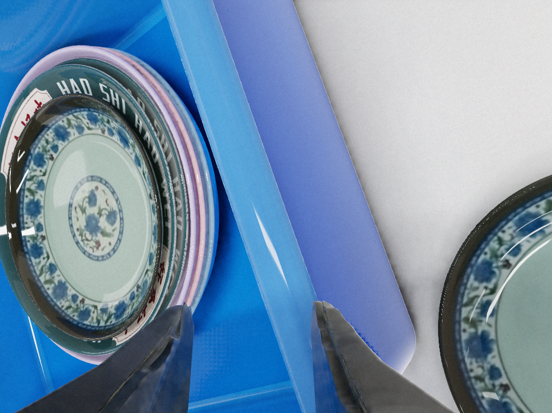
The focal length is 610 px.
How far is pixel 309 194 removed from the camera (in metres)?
0.258

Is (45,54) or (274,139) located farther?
(45,54)

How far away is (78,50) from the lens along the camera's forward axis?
0.369 m

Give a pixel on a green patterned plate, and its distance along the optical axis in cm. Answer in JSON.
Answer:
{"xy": [106, 205], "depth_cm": 37.8}

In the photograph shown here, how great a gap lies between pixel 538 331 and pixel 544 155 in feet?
0.251

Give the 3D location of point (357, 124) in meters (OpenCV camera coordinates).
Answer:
(0.042, -0.042, 0.316)

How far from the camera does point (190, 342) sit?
145 mm

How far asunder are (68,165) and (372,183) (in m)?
0.202

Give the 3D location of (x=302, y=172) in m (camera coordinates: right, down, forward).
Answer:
(0.011, -0.014, 0.260)

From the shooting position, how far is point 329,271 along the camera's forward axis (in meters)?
0.248

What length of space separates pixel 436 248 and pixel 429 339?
4.6 centimetres

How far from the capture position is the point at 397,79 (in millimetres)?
300

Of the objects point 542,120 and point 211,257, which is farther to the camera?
point 211,257

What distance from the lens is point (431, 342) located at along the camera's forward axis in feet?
0.995

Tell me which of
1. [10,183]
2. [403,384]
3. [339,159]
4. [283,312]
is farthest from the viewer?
[10,183]

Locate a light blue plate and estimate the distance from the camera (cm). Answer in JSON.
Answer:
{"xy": [186, 116], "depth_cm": 33.9}

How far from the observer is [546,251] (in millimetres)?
262

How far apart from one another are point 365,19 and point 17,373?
38.2cm

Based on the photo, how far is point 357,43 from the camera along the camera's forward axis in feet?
1.019
